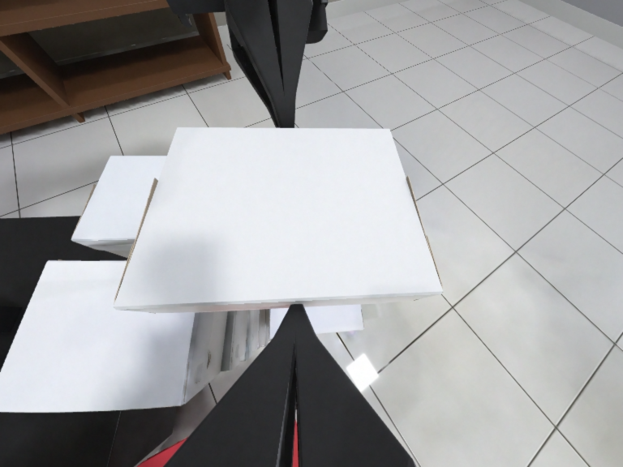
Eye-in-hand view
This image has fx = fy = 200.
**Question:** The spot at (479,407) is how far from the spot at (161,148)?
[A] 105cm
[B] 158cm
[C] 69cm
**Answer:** B

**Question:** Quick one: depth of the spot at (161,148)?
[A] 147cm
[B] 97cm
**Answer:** B

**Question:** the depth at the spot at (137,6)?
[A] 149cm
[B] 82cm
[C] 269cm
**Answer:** B

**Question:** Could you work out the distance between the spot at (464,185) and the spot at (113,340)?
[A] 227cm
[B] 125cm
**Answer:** B

